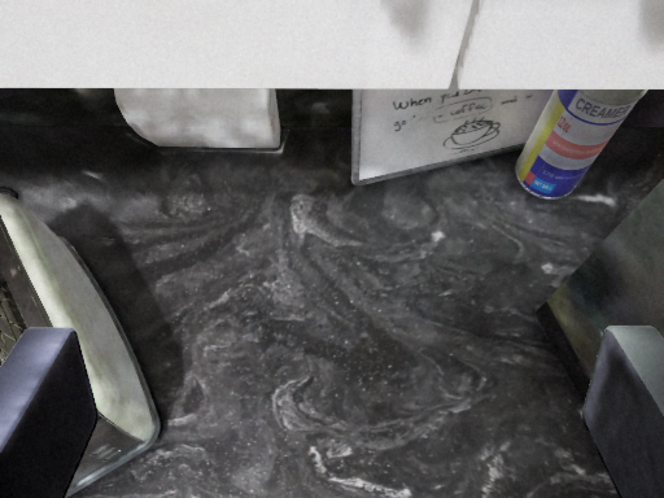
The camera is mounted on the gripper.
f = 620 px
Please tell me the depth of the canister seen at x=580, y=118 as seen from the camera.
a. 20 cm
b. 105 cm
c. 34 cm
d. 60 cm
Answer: d
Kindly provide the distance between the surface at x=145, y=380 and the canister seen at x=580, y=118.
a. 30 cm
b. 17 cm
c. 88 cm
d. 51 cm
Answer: d
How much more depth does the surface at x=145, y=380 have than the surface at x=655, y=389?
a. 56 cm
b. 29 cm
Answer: a
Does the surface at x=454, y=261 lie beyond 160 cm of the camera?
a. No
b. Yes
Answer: a
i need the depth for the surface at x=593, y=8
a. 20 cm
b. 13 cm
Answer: a
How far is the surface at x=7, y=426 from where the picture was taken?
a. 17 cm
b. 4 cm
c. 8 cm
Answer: c
